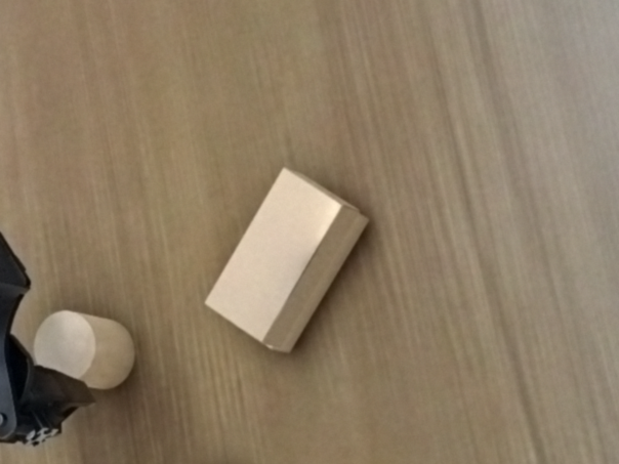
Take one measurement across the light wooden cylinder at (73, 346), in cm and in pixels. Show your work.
True span: about 4.2 cm
Edge pixels: (34, 337), (134, 361)
Span in pixels = sqrt((134 - 34)^2 + (361 - 337)^2) = 103 px
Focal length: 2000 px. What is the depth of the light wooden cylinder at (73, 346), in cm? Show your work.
Distance from the camera = focal length * true span / span in pixels = 2000 * 4.2 / 103 = 81.6 cm
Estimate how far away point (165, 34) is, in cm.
81.8
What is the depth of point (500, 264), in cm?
72.7
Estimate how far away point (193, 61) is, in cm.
80.9
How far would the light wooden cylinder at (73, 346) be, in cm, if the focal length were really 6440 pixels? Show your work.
Distance from the camera = focal length * true span / span in pixels = 6440 * 4.2 / 103 = 262.6 cm
